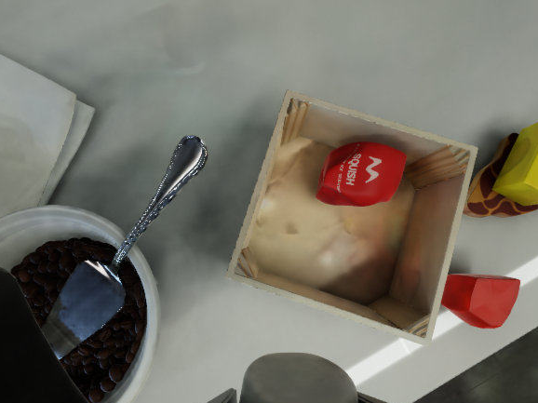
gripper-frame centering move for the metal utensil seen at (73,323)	15 centimetres left, 4 centimetres down
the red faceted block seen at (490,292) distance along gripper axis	8 centimetres
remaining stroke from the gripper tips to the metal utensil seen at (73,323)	9 centimetres
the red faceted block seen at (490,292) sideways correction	15 centimetres right
